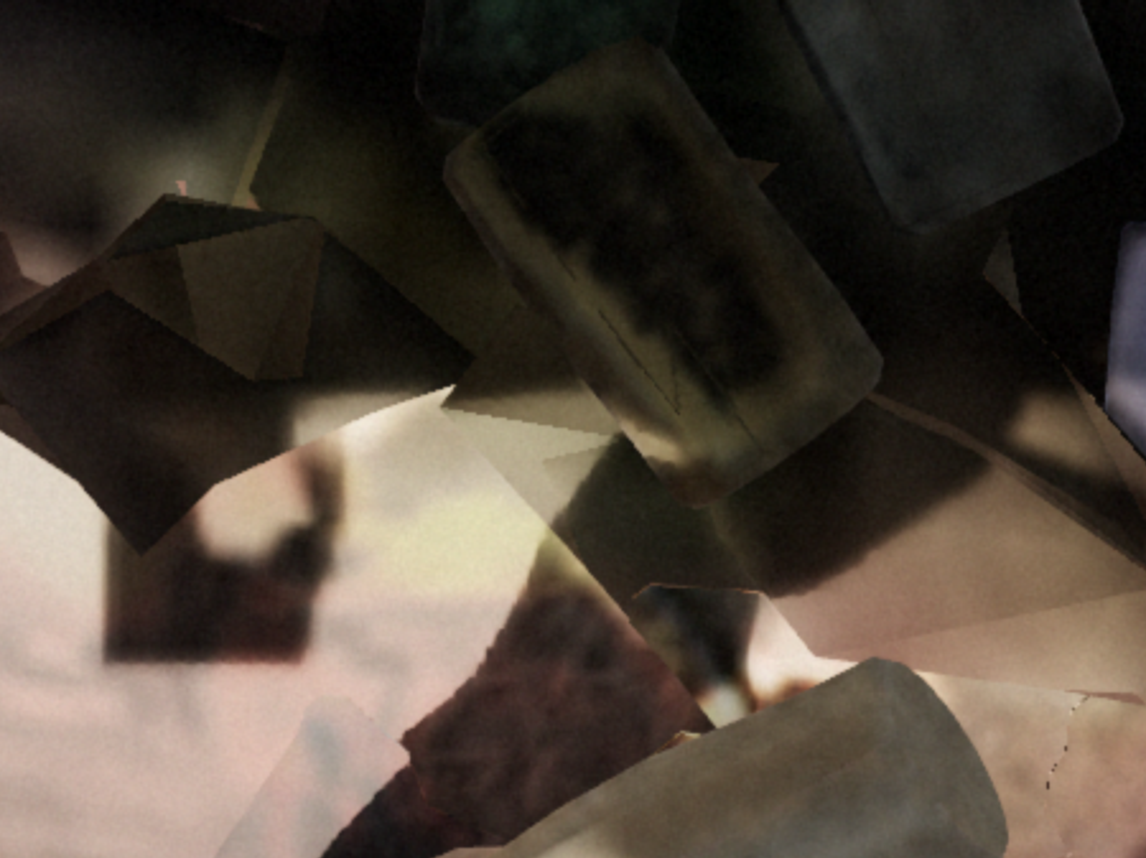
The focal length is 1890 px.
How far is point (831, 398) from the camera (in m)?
0.120
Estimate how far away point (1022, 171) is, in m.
0.118
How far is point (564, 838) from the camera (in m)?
0.099
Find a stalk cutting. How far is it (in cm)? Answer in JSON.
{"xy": [691, 271], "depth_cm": 11.8}
